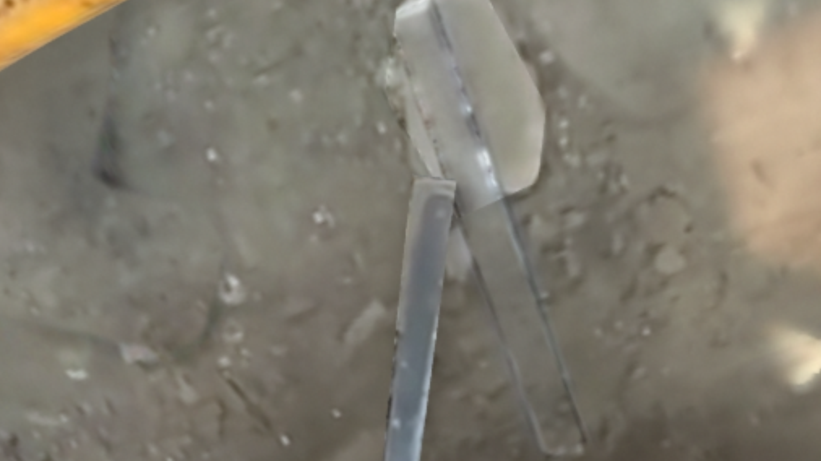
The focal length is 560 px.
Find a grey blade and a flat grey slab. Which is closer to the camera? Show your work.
Grey blade: at (401, 447), depth ≈ 17.1 cm
Flat grey slab: at (453, 41), depth ≈ 13.6 cm
Depths: 13.6 < 17.1
Answer: flat grey slab
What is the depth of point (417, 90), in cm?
14.0
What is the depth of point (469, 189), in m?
0.146
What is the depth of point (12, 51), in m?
0.123
